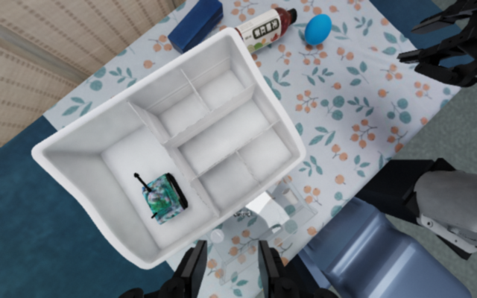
Tell me whether the jaws would still fall short of the green toy tank once pushed 2 cm along their axis. Reply YES or NO. -> YES
I want to touch the white divided tray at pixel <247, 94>. How should I move, in my own frame? -> 1.6 cm to the right; 15.1 cm up; 4.7 cm forward
left or right for the small cylinder -> right
Per the end effector's camera, does it need to go up or down to point at the green toy tank? -> up
Nearest to the fingers out of the spot at pixel <193, 216> and the spot at pixel <266, 112>? -> the spot at pixel <193, 216>
